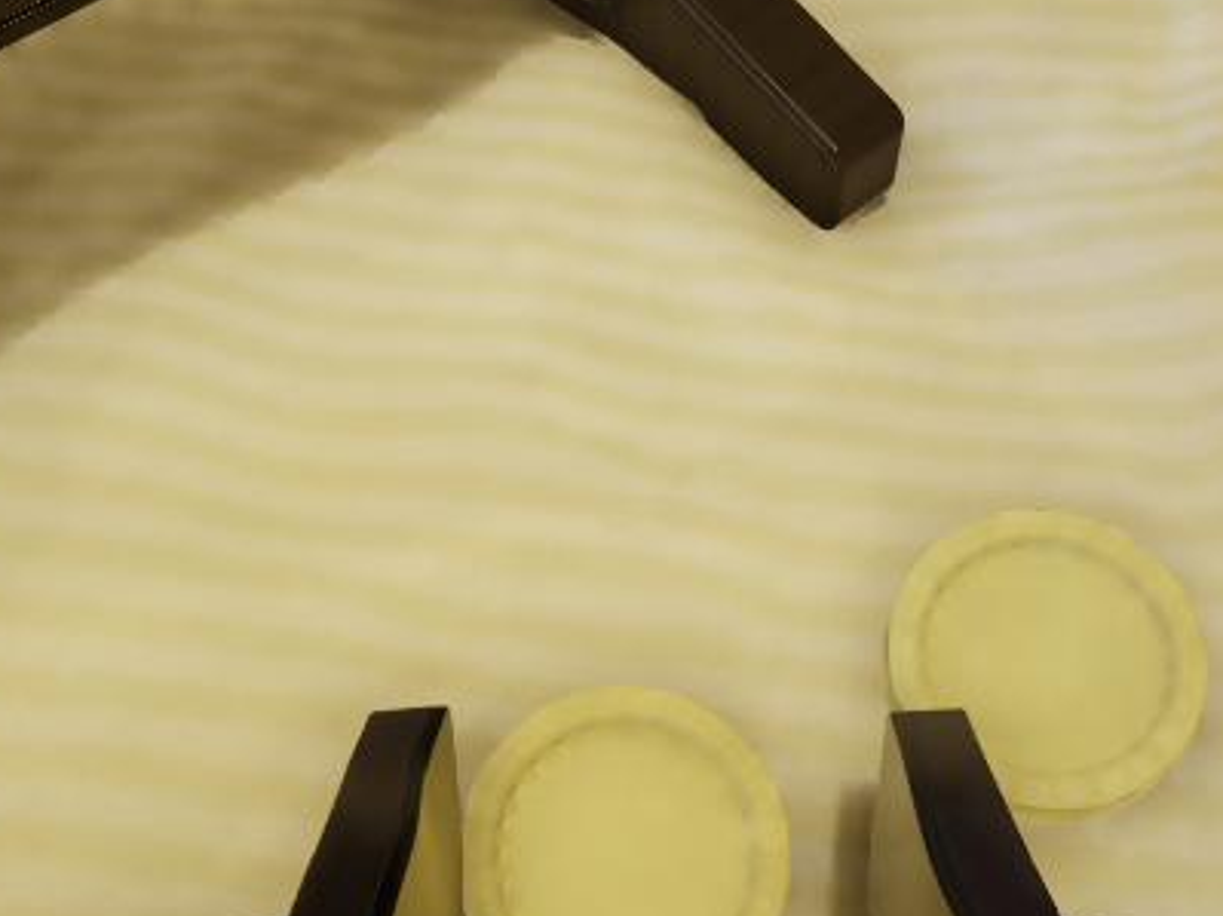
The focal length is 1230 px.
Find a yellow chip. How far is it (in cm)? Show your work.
Position in the image: (648, 899)
Opposite edges: (463, 862), (790, 862)
Size in the image = 790 − 463 = 327 px
Real size ≈ 3.0 cm
Distance = focal length × real size / size in the image = 1230 × 3.0 / 327 = 11.3 cm
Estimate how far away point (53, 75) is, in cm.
17.8
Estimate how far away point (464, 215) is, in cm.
16.2
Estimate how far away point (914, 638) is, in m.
0.126
